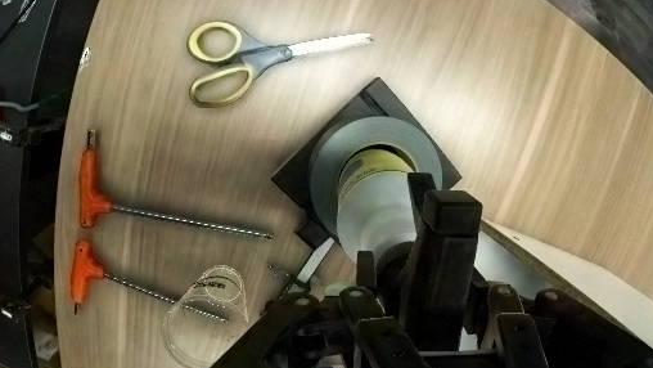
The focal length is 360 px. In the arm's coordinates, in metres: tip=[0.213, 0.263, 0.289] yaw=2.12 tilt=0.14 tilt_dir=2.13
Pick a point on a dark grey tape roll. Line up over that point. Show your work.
Dark grey tape roll: pixel (337, 143)
Spot straight below the gripper: (349, 181)
Gap right in the image ~ -0.013 m
Gap up in the image ~ 0.038 m
Image right, in the arm's axes = (cos(yaw), sin(yaw)) = (cos(2.12), sin(2.12)) = (-0.522, 0.853)
Image up, in the arm's axes = (-sin(yaw), cos(yaw)) = (-0.853, -0.522)
Move = gap right * image right + gap up * image up = -0.013 * (-0.522, 0.853) + 0.038 * (-0.853, -0.522) = (-0.026, -0.031) m
Target = tip + move = (0.213, 0.263) + (-0.026, -0.031) = (0.187, 0.232) m
Length of the move = sqrt((-0.026)**2 + (-0.031)**2) = 0.040 m
Lined up before moving (within 0.02 m)? 0.040 >= 0.02, so no
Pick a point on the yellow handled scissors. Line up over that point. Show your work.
Yellow handled scissors: pixel (251, 55)
Spot straight below the gripper: (349, 181)
Gap right in the image ~ -0.095 m
Gap up in the image ~ 0.124 m
Image right, in the arm's axes = (cos(yaw), sin(yaw)) = (cos(2.12), sin(2.12)) = (-0.522, 0.853)
Image up, in the arm's axes = (-sin(yaw), cos(yaw)) = (-0.853, -0.522)
Move = gap right * image right + gap up * image up = -0.095 * (-0.522, 0.853) + 0.124 * (-0.853, -0.522) = (-0.056, -0.146) m
Target = tip + move = (0.213, 0.263) + (-0.056, -0.146) = (0.157, 0.117) m
Length of the move = sqrt((-0.056)**2 + (-0.146)**2) = 0.156 m
Lined up before moving (within 0.02 m)? 0.156 >= 0.02, so no
